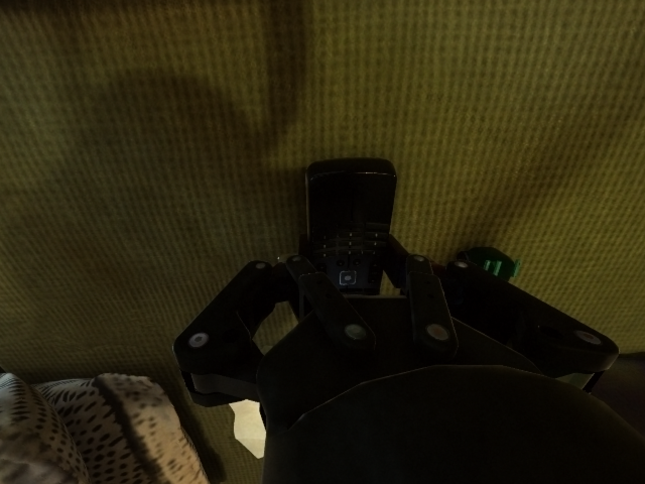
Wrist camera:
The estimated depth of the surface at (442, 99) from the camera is 14.4 cm.
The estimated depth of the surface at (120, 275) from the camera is 17.4 cm.
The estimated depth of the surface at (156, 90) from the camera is 12.8 cm.
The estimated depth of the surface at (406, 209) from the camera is 17.4 cm.
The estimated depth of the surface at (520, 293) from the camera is 10.1 cm.
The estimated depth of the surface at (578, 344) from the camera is 7.7 cm.
